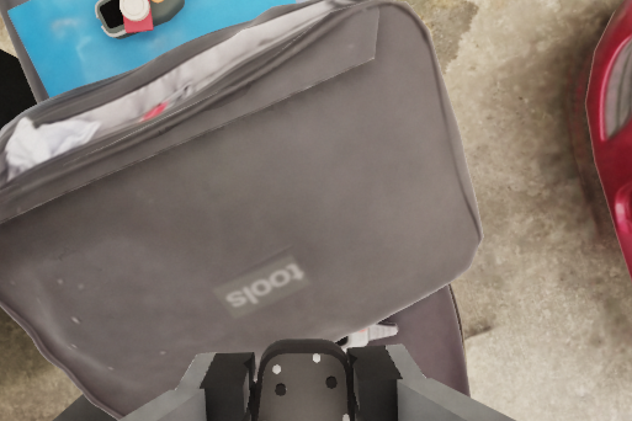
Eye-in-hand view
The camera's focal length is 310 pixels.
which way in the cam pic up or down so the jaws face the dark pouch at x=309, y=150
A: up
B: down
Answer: A
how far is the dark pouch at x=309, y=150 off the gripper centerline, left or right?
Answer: Right 0.4 centimeters
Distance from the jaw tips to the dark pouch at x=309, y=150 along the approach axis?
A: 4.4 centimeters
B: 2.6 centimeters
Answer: A
